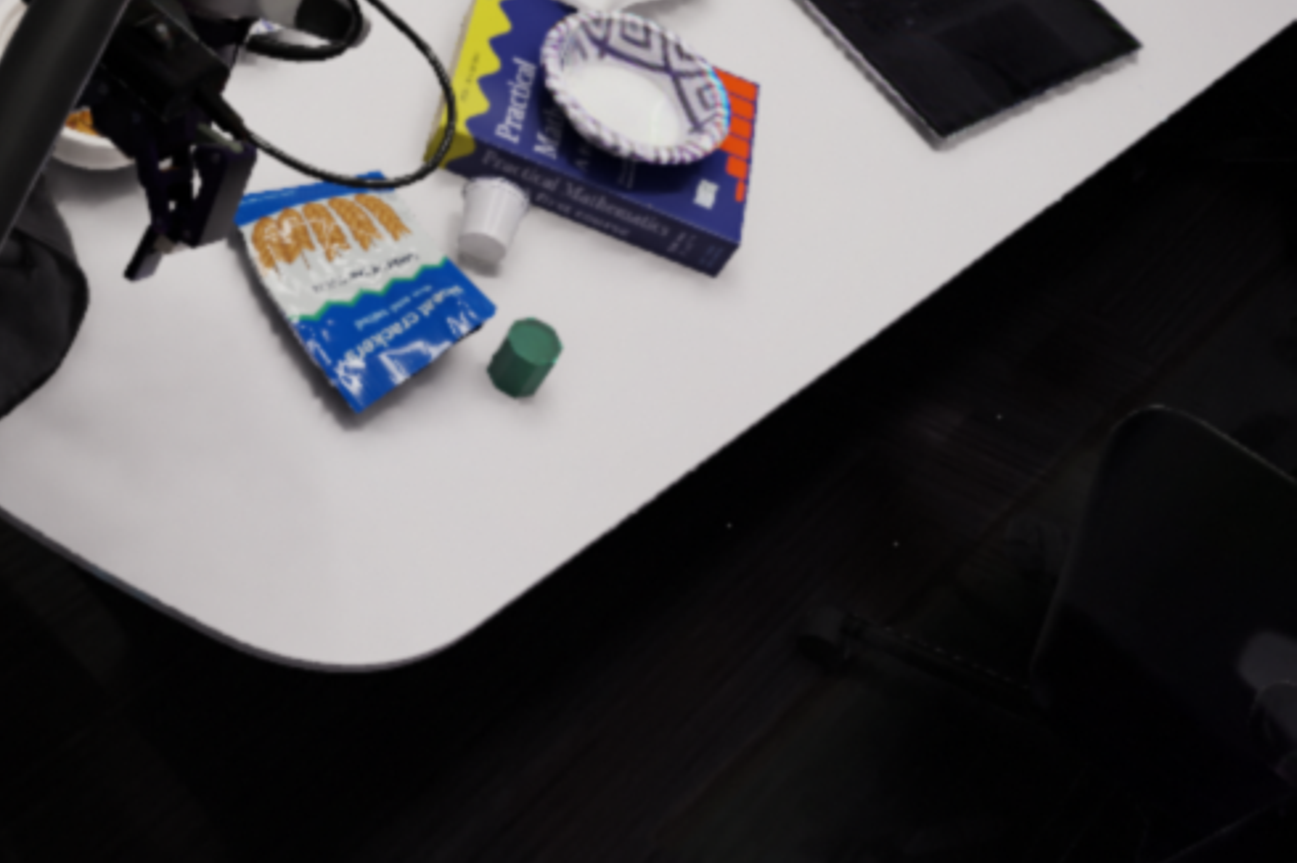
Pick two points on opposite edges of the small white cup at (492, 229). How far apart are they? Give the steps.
Real size ≈ 6.1 cm
Opposite edges: (490, 264), (496, 177)
Size in the image = √((496 - 490)² + (264 - 177)²) = 87 px
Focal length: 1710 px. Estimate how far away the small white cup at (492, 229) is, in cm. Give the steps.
Distance = focal length · real size / size in the image = 1710 · 6.1 / 87 = 119.9 cm
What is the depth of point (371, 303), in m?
1.127
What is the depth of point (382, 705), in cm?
181.3
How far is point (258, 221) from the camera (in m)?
1.139
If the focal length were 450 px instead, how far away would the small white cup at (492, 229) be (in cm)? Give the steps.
Distance = focal length · real size / size in the image = 450 · 6.1 / 87 = 31.6 cm
